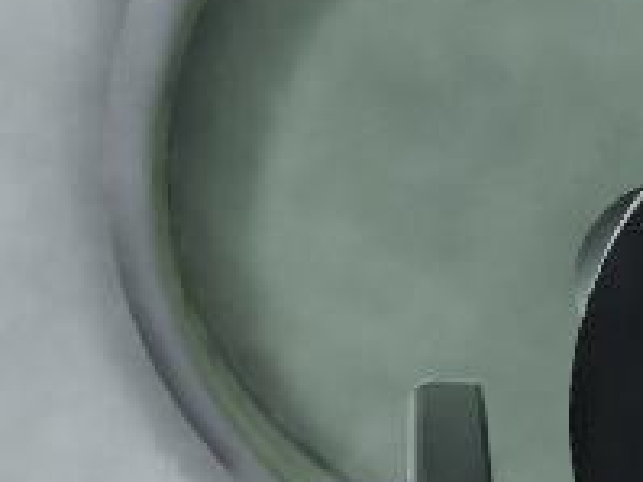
how far past the point at (428, 412) is the point at (69, 376), depth-wise About 9.2 centimeters.
If I'm looking through this camera, how far away is the point at (460, 412)? About 15.4 centimeters.
How far is the point at (30, 11) from the point at (428, 412)? About 9.2 centimeters.
So how far away from us is the point at (8, 480) in this picture? About 25.6 centimeters.
Depth to the point at (30, 11), please. About 21.7 centimeters.
